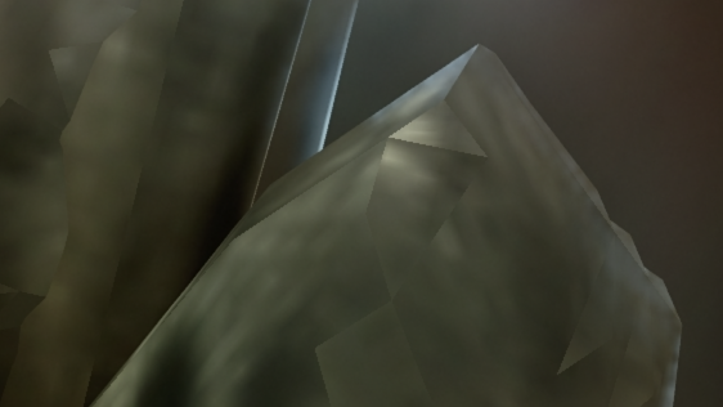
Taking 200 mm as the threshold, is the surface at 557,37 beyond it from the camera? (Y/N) N.
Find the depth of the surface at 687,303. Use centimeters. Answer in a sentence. From where the picture was taken, the surface at 687,303 is about 12.0 cm away.
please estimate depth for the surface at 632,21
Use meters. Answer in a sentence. The surface at 632,21 lies at roughly 0.112 m from the camera.
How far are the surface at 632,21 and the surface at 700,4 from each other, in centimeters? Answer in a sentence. A straight line from the surface at 632,21 to the surface at 700,4 would be 0.7 cm long.
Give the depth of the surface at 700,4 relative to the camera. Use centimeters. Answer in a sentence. The range from the camera to the surface at 700,4 is 11.2 cm.
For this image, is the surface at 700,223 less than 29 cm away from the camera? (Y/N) Y.
